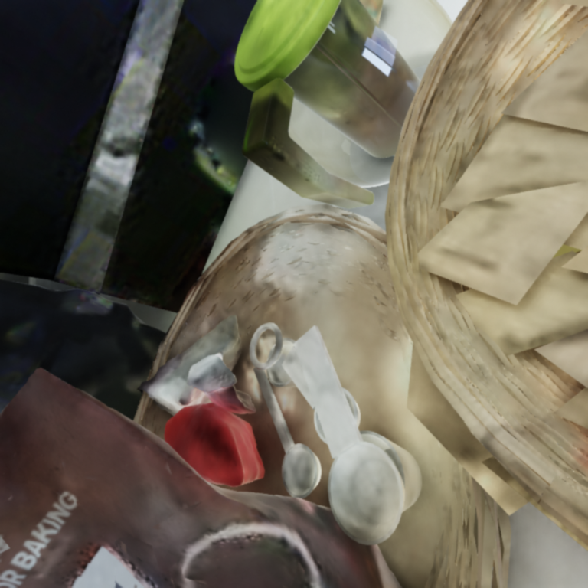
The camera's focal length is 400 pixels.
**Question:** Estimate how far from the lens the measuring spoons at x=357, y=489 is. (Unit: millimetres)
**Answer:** The depth is 185 millimetres.

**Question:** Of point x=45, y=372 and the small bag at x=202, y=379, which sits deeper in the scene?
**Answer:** The small bag at x=202, y=379, I'd say.

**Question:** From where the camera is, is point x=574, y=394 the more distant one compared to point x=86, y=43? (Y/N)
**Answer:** N

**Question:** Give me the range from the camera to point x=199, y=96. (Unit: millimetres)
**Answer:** 369 millimetres, roughly.

